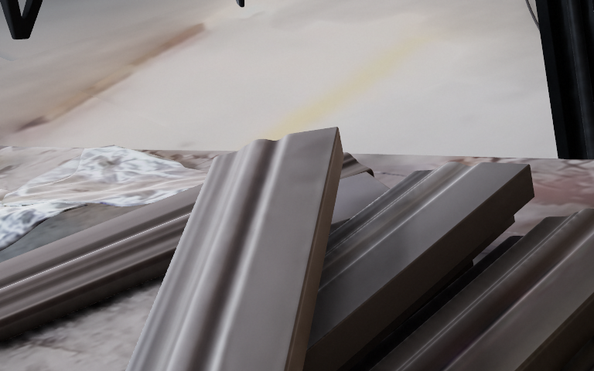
The depth of pixel x=572, y=22 is 166.7 cm.
Comparing pixel x=378, y=185 and the moulding at x=240, y=304, the smaller distance from the camera belongs to the moulding at x=240, y=304.
Between pixel x=528, y=335 and pixel x=209, y=176, the one more in the foreground is pixel x=528, y=335.
In camera coordinates, pixel x=578, y=91 has a depth of 171.3 cm.
As the crow flies, the moulding at x=240, y=304 to pixel x=447, y=318 is 11.3 cm.
A straight line from pixel x=209, y=176 to pixel x=528, y=335 would be 25.9 cm long.
From the viewpoint of this photo, pixel x=447, y=318 is 78.4 cm away.
